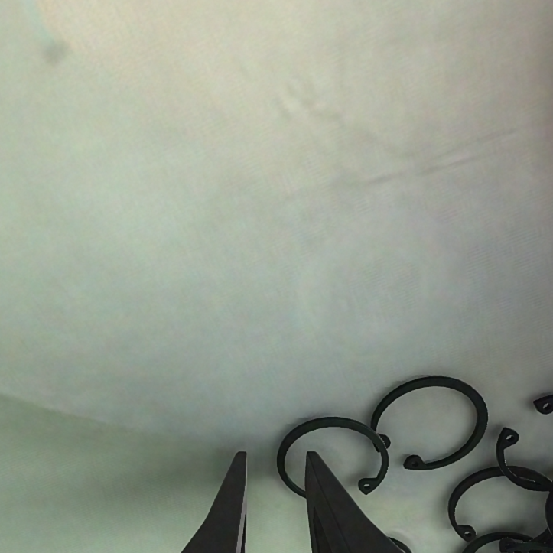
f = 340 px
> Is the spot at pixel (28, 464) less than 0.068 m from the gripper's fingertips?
no
